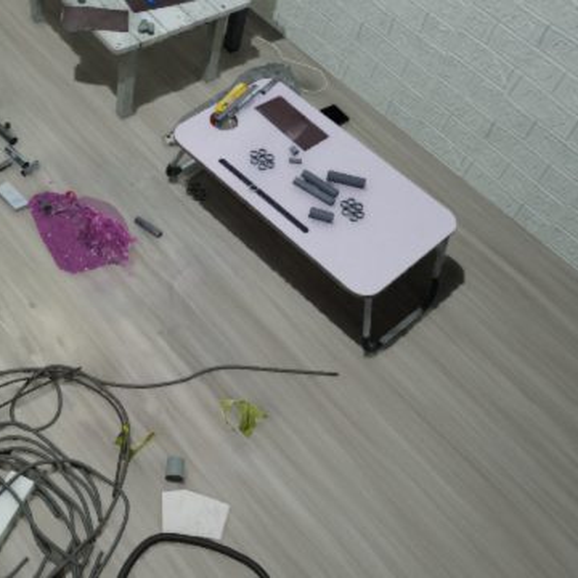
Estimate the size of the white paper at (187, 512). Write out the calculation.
Real size: about 14.9 cm
Opposite edges: (162, 509), (226, 517)
Size in the image = sqrt((226 - 162)^2 + (517 - 509)^2) = 64 px
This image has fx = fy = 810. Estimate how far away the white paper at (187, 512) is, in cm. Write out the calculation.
Depth = focal length * real size / size in the image = 810 * 14.9 / 64 = 188.6 cm
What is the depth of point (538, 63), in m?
2.243
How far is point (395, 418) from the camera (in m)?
2.094
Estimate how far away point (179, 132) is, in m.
2.227
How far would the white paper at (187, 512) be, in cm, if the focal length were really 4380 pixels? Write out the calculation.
Depth = focal length * real size / size in the image = 4380 * 14.9 / 64 = 1019.7 cm
